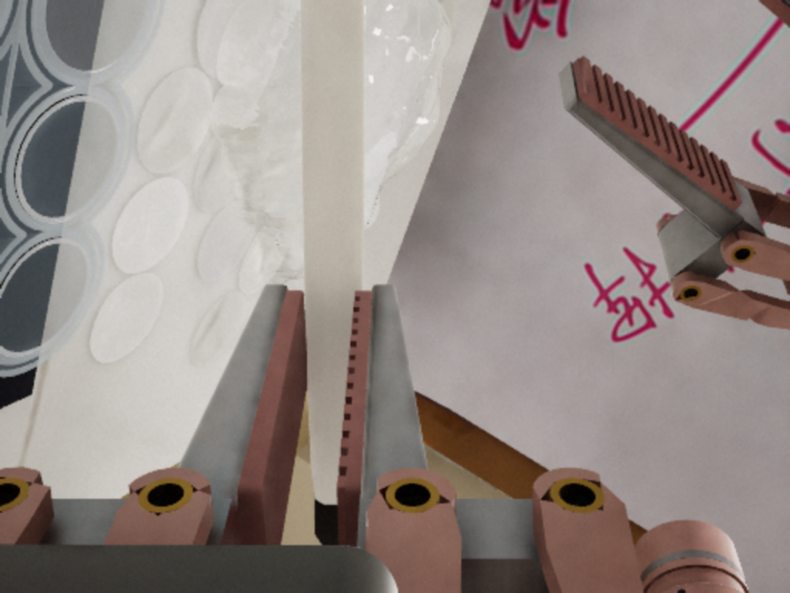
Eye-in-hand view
Q1. From the tips of the fingers, how far is it to the disc at (222,11) in centimetres? Format: JSON
A1. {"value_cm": 29.0}

